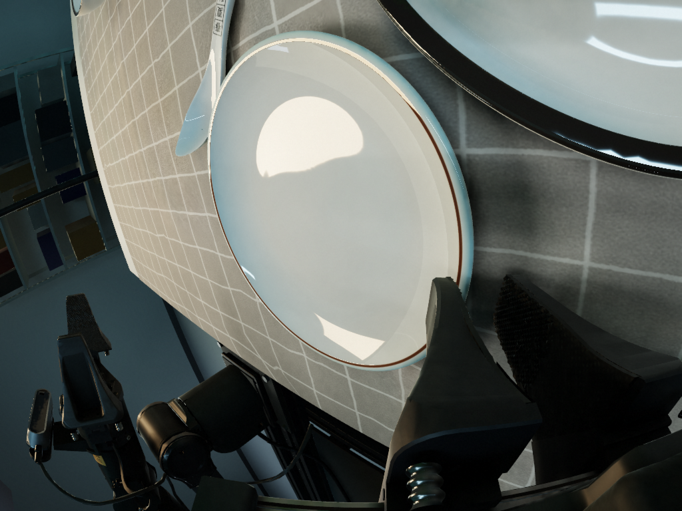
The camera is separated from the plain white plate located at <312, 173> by 17.5 cm.
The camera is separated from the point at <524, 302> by 10.2 cm.
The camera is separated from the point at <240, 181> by 21.9 cm.
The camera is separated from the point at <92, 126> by 55.6 cm.
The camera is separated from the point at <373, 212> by 15.8 cm.
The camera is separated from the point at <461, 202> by 11.2 cm.
